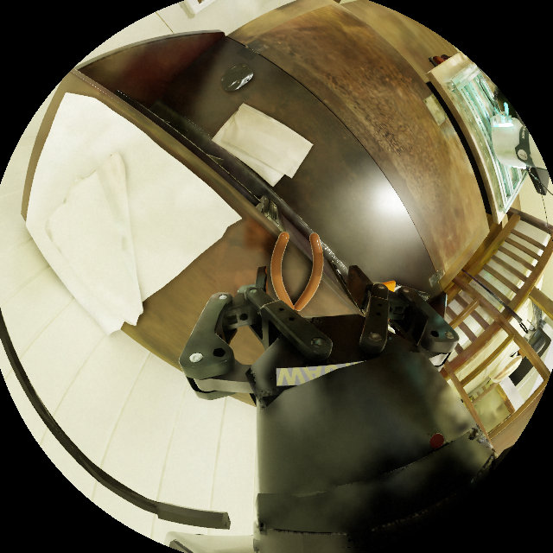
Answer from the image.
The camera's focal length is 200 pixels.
Estimate the camera's range to the folded paper at [284, 146]. Use cm. -> roughly 34.8 cm
Which one is farther, camera-wise: the spot at [166, 431] or the spot at [188, 400]? -> the spot at [188, 400]
At what distance from the camera does the spot at [471, 282] appear (cm)? -> roughly 83.0 cm
I'd like to know the distance between the spot at [188, 400] and the folded paper at [284, 146]. Use cm. -> roughly 50.8 cm
Can you tell if the spot at [184, 267] is closer to the camera than the spot at [318, 369]? Write 1 for yes and 0 for no. -> 0
Please tell me the depth of the spot at [239, 302] as seen from the camera. Use cm. -> roughly 12.0 cm
Give me the depth of the spot at [271, 395]. Use cm. -> roughly 6.2 cm
